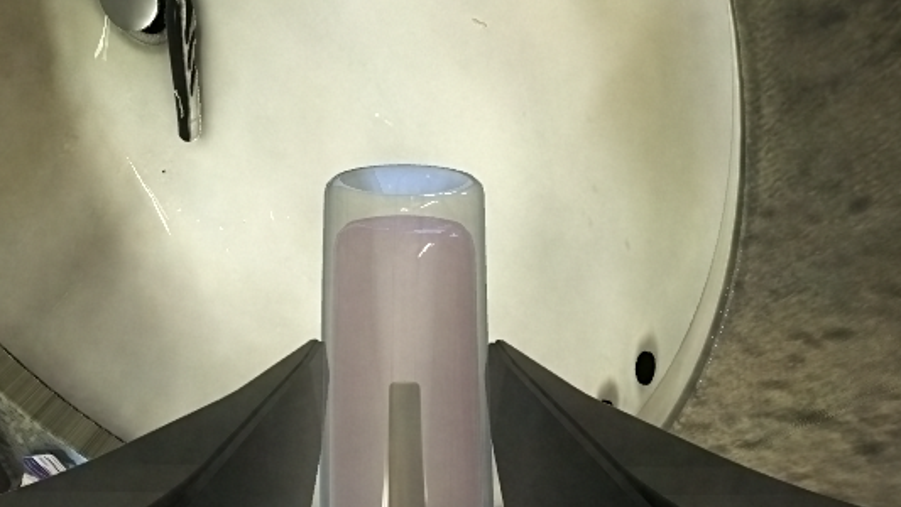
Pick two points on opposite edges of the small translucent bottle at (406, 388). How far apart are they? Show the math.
Actual size ≈ 3.0 cm
Endpoints: (323, 388), (489, 388)
Size in the image = 489 − 323 = 166 px
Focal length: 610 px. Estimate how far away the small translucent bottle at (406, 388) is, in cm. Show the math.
Depth = focal length × actual size / size in the image = 610 × 3.0 / 166 = 11.0 cm
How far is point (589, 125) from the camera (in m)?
0.225
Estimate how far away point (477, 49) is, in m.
0.254
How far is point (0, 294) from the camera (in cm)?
34.9
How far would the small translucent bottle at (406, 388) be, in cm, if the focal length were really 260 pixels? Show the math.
Depth = focal length × actual size / size in the image = 260 × 3.0 / 166 = 4.7 cm
